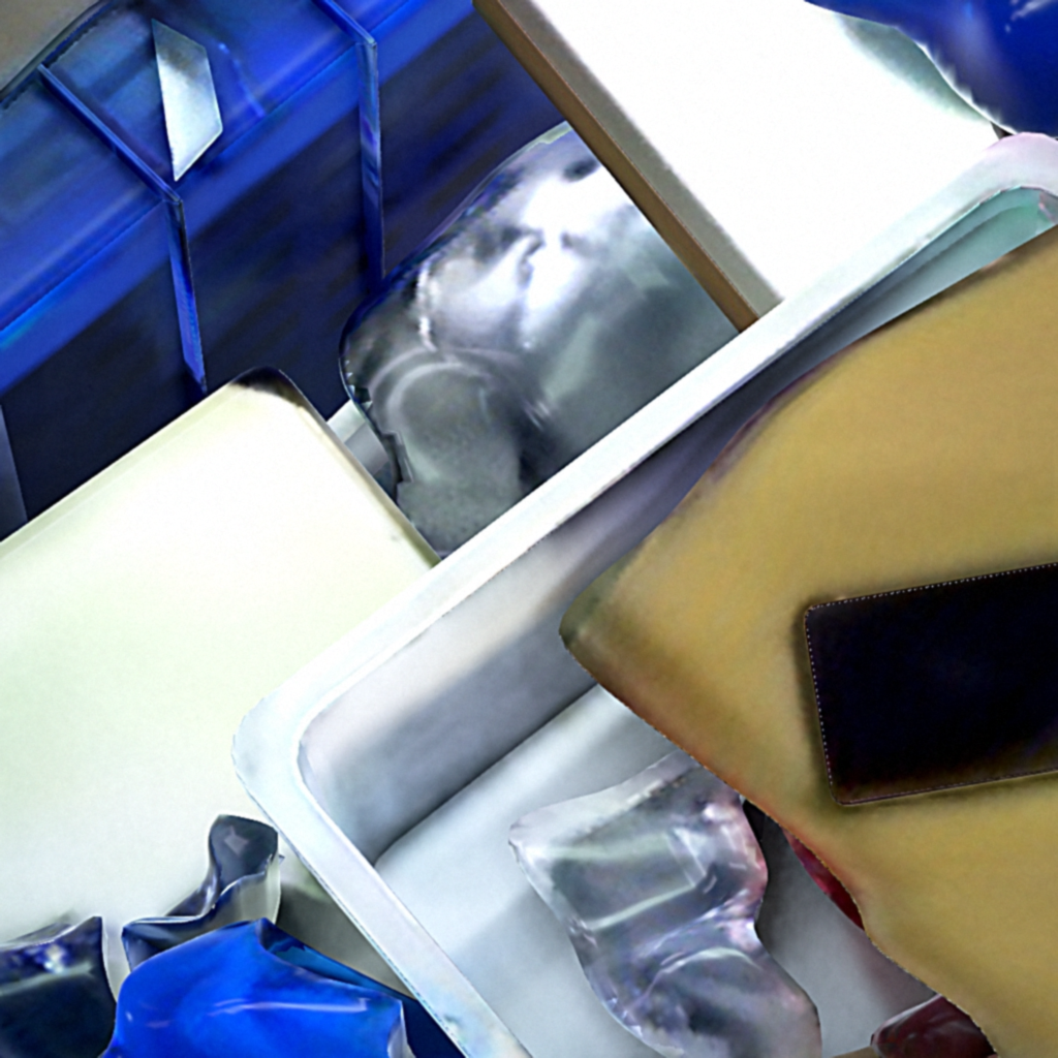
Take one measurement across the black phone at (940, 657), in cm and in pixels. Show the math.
Real span ~ 8.5 cm
Edge pixels: (928, 583), (962, 787)
Span in the image = sqrt((962 - 928)**2 + (787 - 583)**2) = 207 px
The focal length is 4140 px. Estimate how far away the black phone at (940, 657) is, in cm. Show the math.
Distance from the camera = focal length * real span / span in the image = 4140 * 8.5 / 207 = 170.0 cm
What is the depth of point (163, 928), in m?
1.67
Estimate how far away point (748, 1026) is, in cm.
168.5
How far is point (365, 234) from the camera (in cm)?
232.8
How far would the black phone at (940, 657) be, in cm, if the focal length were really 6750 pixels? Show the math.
Distance from the camera = focal length * real span / span in the image = 6750 * 8.5 / 207 = 277.2 cm
